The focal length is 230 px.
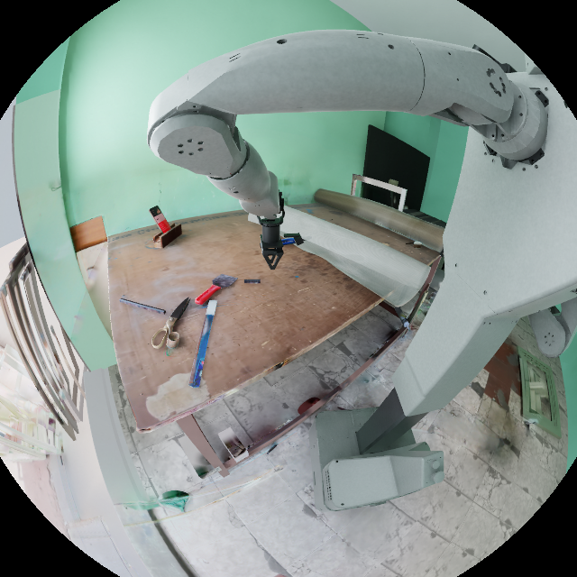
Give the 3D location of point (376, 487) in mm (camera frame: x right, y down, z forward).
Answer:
(303, 685, 542)

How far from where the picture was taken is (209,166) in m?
0.300

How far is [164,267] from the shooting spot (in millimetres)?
834

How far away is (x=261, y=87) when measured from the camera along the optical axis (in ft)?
0.546

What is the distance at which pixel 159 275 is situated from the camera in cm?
78.3

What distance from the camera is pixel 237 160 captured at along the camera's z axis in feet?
1.037

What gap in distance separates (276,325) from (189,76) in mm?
590

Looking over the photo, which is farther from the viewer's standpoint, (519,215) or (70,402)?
(70,402)

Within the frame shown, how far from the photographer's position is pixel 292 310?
0.699 m

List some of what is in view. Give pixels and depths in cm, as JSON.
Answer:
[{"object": "whitish mesh roll", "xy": [390, 268], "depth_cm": 78.8}, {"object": "scissors", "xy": [174, 336], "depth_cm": 54.3}, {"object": "long flat blue strip", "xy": [202, 354], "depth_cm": 51.7}, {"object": "red handled scraper", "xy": [224, 279], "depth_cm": 79.5}]

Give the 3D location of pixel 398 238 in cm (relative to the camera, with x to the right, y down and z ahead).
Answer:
(75.7, -34.6, 144.3)

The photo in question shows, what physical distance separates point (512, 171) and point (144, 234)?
146.3cm

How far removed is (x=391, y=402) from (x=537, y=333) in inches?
20.95

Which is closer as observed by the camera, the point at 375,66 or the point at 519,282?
the point at 375,66

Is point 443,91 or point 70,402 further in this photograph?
point 70,402

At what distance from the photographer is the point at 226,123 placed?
0.754ft

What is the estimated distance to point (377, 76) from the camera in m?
0.152

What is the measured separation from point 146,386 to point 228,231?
3.131ft
